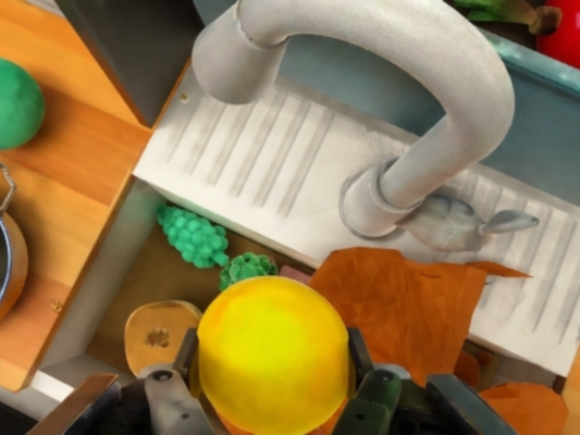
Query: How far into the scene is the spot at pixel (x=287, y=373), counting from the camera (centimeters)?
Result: 16.9 cm
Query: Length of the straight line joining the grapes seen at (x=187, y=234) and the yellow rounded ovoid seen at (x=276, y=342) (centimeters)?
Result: 24.4 cm
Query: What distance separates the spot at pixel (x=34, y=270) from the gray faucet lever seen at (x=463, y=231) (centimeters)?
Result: 27.8 cm
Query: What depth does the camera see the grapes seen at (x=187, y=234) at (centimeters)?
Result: 39.9 cm
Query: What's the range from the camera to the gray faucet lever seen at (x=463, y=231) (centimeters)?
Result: 27.2 cm
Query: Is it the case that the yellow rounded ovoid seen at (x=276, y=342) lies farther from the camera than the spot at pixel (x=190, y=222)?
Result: no
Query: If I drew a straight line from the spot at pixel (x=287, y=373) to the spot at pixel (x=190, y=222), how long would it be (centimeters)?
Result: 25.3 cm
